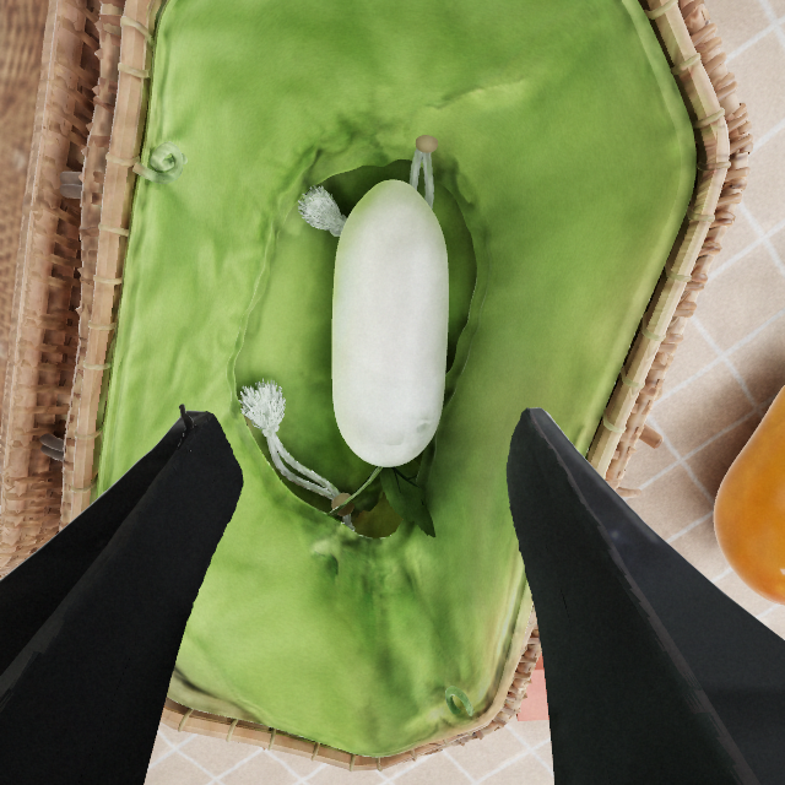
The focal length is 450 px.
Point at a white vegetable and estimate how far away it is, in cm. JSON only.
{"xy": [368, 306], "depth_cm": 18.1}
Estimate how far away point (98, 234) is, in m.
0.118
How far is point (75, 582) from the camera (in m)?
0.058
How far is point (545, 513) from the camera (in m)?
0.082
